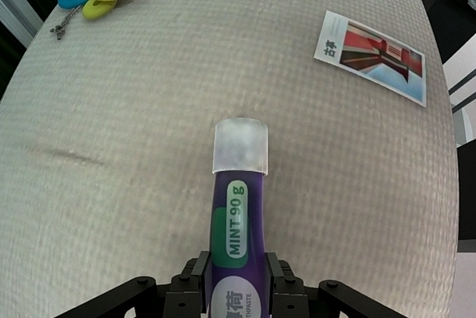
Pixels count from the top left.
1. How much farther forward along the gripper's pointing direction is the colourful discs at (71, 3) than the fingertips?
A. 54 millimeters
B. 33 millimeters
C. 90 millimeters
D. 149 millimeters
D
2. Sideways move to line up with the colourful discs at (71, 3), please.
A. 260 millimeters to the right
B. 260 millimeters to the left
B
